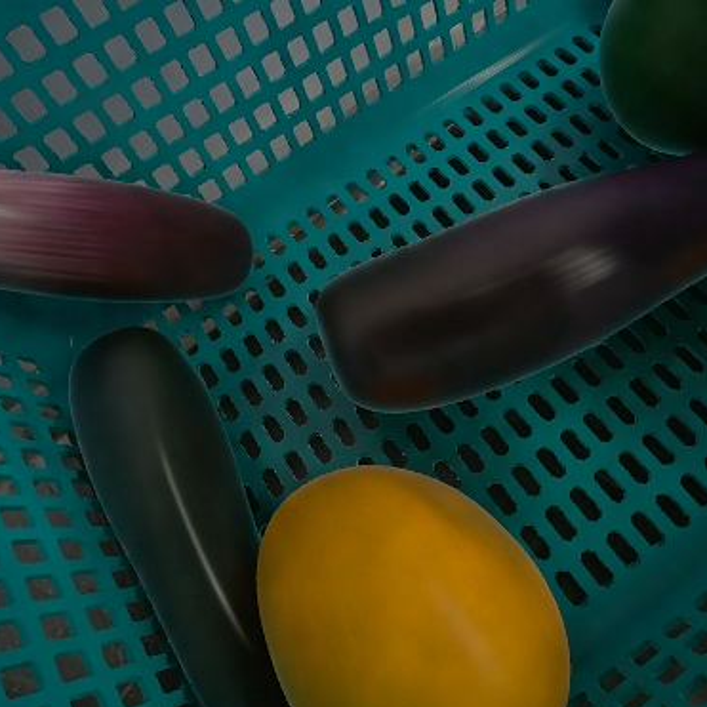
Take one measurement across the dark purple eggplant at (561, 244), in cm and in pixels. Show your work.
Real span ~ 4.8 cm
Edge pixels: (539, 190), (601, 340)
Span in the image = sqrt((601 - 539)**2 + (340 - 190)**2) = 162 px
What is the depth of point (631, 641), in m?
0.157
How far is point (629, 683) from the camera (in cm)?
14.1
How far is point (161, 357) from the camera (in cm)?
18.3
